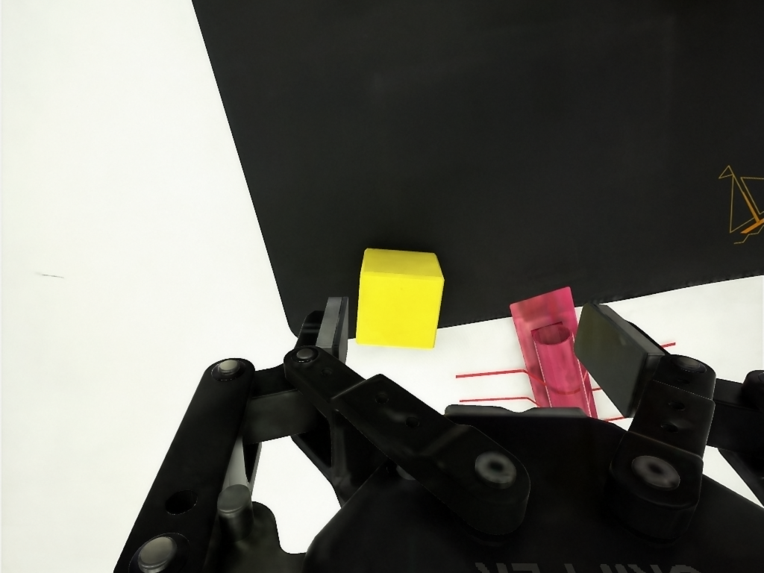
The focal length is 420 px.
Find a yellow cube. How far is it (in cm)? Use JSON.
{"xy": [398, 320], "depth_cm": 25.7}
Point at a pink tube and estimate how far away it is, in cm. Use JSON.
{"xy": [545, 332], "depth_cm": 31.4}
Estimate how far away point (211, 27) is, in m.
0.24
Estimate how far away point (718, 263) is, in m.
0.29
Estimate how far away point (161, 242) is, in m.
0.30
